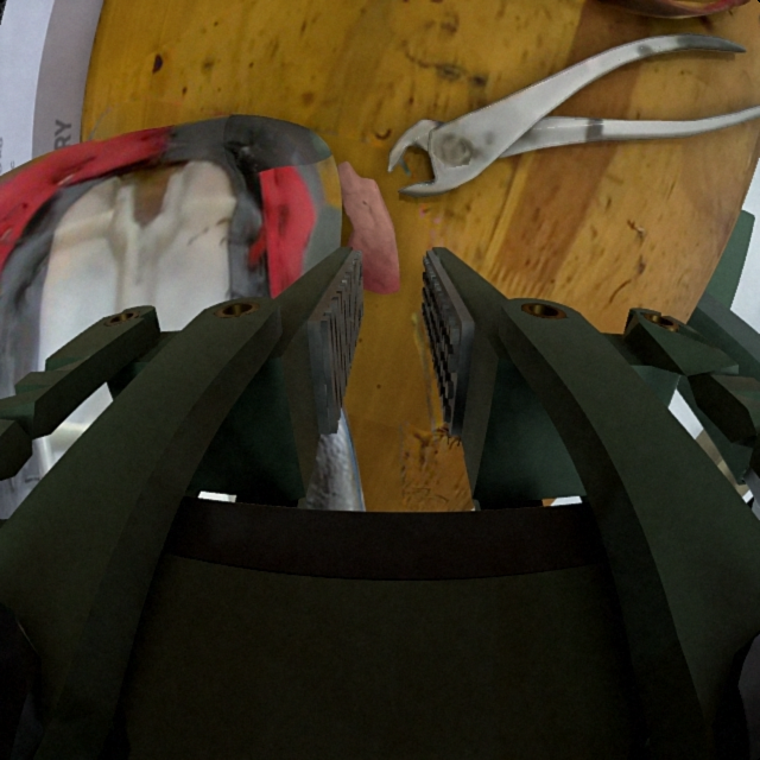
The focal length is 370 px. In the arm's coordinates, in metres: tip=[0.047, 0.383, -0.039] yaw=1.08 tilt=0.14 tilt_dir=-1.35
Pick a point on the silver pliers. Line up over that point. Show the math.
Silver pliers: at (510, 118)
Going straight down, the gripper lands at: (403, 249)
Offset right in the picture ≈ 0.040 m
Offset up in the picture ≈ 0.058 m
Picture right, in the arm's axes = (cos(yaw), sin(yaw)) = (cos(1.08), sin(1.08)) = (0.471, 0.882)
Picture up, in the arm's axes = (-sin(yaw), cos(yaw)) = (-0.882, 0.471)
Move = offset right × picture right + offset up × picture up = 0.040 × (0.471, 0.882) + 0.058 × (-0.882, 0.471) = (-0.032, 0.063) m
Goal = tip + move = (0.047, 0.383) + (-0.032, 0.063) = (0.015, 0.446) m
Length of the move = √((-0.032)² + 0.063²) = 0.071 m
Already lined up (within 0.02 m)? 0.071 ≥ 0.02, so no
